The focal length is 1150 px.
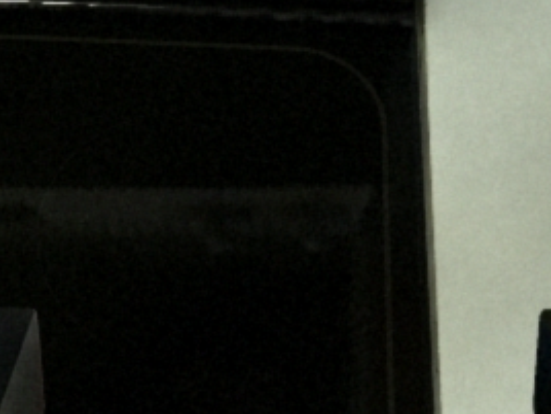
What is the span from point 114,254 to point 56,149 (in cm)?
7.5

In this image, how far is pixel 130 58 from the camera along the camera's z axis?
67.9 centimetres

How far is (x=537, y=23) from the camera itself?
704 millimetres

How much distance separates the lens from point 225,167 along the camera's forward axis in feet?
2.116

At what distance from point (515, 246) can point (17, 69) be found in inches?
11.91

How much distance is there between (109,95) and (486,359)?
10.18 inches

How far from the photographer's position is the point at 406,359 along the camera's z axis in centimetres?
59.4

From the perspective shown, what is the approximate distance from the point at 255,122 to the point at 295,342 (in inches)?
5.36

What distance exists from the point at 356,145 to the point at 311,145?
0.084ft

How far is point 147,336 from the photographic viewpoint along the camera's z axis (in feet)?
1.952

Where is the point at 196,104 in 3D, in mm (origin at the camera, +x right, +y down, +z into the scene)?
(-46, -60, 665)

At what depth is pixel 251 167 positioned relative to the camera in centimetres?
64.6

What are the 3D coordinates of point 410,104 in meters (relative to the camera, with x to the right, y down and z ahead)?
(0.078, -0.060, 0.670)

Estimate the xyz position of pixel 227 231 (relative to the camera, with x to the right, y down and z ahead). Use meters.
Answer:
(-0.026, 0.013, 0.626)

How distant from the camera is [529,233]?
63.3cm

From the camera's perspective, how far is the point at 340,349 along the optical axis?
1.954 feet

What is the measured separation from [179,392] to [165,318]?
0.041 meters

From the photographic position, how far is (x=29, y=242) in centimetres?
61.9
